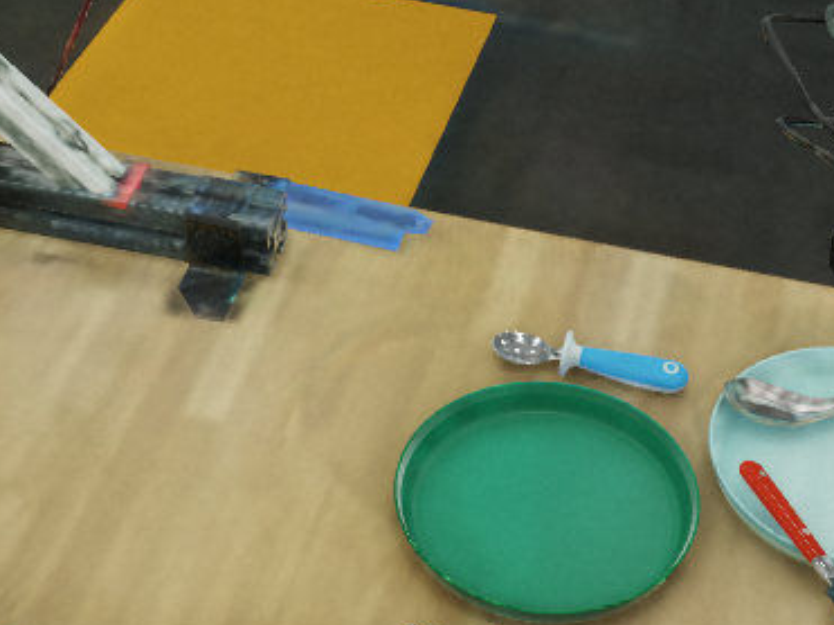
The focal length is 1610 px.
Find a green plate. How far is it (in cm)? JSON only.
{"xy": [558, 509], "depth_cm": 98.0}
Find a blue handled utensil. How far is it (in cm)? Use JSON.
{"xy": [531, 347], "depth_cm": 107.1}
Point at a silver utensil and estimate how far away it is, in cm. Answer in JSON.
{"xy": [740, 394], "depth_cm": 103.6}
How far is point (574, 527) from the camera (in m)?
0.971
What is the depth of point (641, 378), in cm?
104.6
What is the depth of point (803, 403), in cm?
104.5
